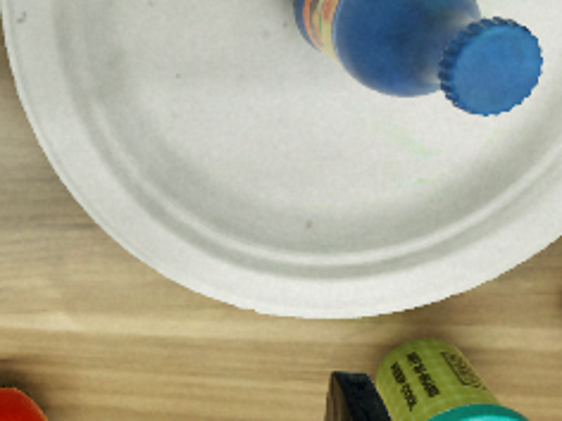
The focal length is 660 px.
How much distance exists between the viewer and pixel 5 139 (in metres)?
0.23

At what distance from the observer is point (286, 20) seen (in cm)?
22.6

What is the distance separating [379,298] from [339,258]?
21 mm

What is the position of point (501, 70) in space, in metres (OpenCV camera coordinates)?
(0.038, -0.025, 0.128)

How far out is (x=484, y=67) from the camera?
12.7cm

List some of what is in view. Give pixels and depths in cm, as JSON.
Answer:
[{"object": "blue bottle", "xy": [384, 3], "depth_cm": 15.6}]

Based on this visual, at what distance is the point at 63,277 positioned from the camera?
9.94 inches

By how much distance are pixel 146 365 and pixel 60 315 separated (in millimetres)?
43

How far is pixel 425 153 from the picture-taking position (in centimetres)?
25.4

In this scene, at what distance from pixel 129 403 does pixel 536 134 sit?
0.19 m

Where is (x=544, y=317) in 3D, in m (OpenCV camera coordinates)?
(0.105, 0.044, 0.296)

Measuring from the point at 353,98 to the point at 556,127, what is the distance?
0.07 m

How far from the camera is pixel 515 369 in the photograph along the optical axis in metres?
0.30

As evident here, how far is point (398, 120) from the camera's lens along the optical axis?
0.25 m

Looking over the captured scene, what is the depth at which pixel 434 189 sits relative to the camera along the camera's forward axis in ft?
0.86
